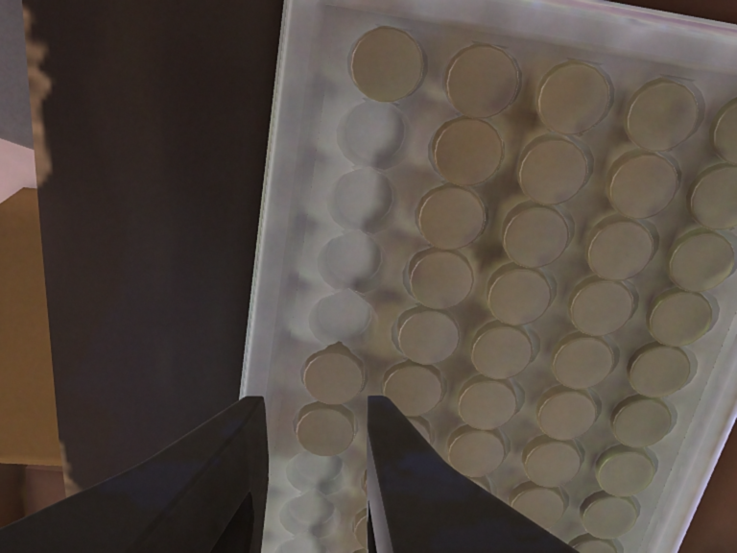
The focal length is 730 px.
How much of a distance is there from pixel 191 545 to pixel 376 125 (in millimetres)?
76

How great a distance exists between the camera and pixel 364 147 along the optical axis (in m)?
0.123

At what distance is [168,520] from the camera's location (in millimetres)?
61

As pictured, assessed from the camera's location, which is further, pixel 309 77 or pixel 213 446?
pixel 309 77

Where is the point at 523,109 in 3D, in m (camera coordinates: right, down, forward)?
(0.025, -0.027, 0.117)

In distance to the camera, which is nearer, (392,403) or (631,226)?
(392,403)

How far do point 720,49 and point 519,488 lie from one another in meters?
0.088

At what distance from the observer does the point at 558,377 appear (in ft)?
0.444

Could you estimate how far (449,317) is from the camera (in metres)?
0.130

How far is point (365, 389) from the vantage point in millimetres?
138

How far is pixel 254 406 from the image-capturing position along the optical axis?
0.099m

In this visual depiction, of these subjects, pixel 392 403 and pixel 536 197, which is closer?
pixel 392 403

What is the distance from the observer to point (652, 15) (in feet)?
0.392

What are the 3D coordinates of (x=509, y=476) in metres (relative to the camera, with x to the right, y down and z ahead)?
(0.028, 0.040, 0.147)

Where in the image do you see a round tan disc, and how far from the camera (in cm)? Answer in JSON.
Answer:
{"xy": [322, 378], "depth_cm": 13.5}

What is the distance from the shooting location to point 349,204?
0.127 m

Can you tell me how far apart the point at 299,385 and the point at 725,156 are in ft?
0.274
